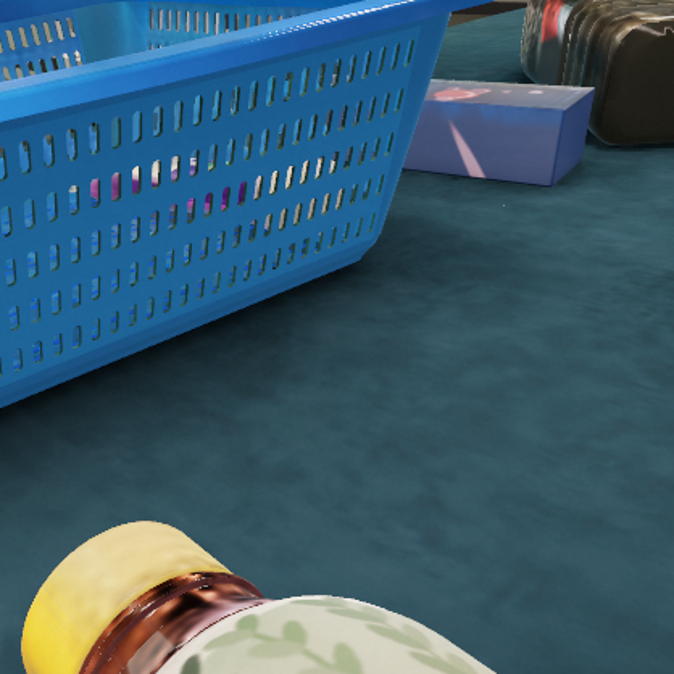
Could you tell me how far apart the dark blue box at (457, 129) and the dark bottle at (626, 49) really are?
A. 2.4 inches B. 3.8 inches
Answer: B
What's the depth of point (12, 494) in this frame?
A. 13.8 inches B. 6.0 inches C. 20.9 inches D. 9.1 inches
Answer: D
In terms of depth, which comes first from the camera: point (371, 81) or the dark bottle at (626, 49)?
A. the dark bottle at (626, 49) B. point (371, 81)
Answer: B
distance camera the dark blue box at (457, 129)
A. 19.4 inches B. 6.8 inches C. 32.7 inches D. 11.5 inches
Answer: A
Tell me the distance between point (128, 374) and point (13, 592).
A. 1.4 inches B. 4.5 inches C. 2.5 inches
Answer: B
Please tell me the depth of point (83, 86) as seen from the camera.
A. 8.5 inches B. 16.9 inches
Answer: A
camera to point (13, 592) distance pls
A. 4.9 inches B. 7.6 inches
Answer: B
